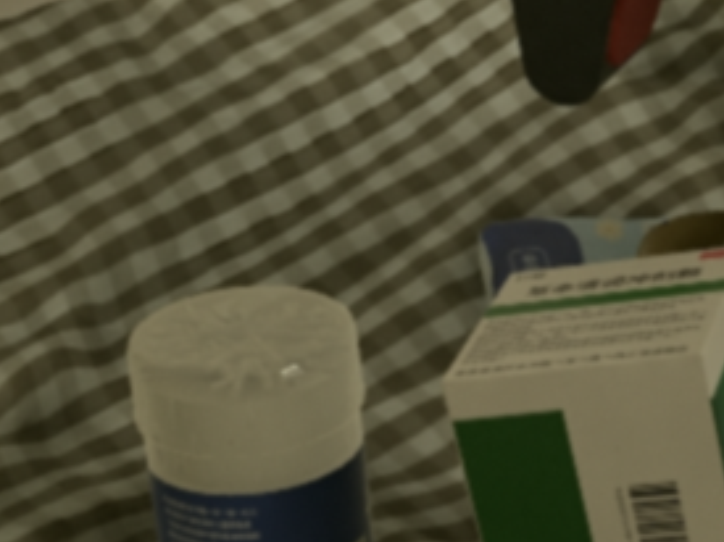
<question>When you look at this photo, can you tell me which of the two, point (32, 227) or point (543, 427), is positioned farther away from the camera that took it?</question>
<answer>Looks like point (32, 227).</answer>
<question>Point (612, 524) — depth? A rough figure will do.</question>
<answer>It's about 54cm away.</answer>
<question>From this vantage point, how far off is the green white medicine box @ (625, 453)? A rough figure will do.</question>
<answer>It's roughly 53cm from the lens.</answer>
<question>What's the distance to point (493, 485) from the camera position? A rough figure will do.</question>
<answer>I'd estimate 55cm.</answer>
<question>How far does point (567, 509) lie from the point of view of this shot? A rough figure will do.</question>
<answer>Point (567, 509) sits about 54cm away.</answer>
